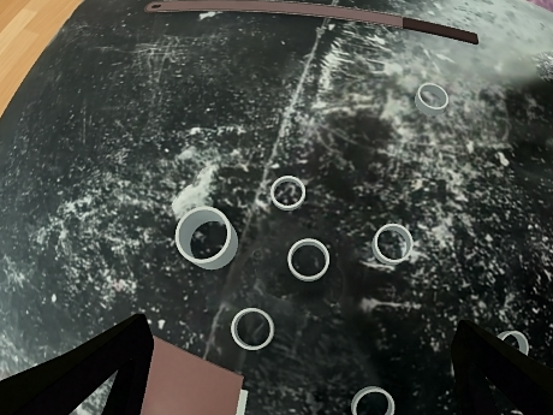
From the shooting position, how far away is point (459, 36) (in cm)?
22.1

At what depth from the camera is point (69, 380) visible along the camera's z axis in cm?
6.6

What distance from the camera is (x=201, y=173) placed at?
0.200 m

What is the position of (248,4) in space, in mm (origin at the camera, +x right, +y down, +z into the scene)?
(-24, -152, 243)

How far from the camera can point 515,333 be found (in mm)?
153

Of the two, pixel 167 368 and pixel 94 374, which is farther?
pixel 167 368

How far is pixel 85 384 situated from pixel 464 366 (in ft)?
0.343

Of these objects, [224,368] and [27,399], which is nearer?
[27,399]

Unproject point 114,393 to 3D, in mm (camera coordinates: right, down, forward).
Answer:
(-50, 55, 92)

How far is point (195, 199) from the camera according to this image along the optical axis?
0.195 meters

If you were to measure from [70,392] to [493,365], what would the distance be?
0.103 metres

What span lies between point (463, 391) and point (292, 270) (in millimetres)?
100

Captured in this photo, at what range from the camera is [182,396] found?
0.161 metres

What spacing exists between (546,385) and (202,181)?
0.594 ft

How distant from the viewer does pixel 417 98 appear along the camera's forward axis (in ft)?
0.664

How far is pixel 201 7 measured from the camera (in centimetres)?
24.6

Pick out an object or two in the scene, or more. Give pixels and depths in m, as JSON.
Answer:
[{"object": "long mauve-brown strip", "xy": [272, 6], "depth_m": 0.241}]
